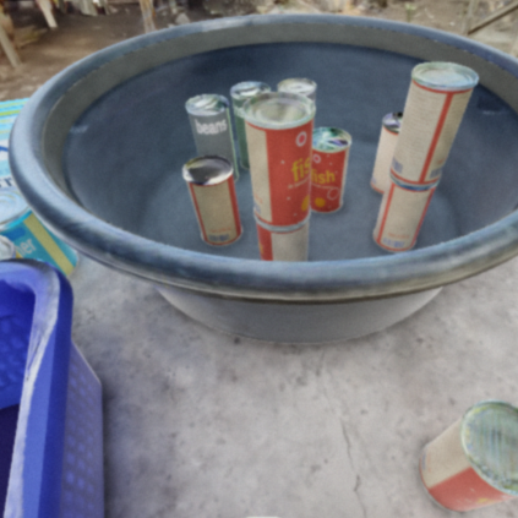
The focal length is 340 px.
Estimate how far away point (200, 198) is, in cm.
35.0
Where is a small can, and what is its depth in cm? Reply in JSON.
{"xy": [287, 124], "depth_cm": 21.9}
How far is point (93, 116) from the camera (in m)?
0.371
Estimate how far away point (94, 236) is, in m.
0.200
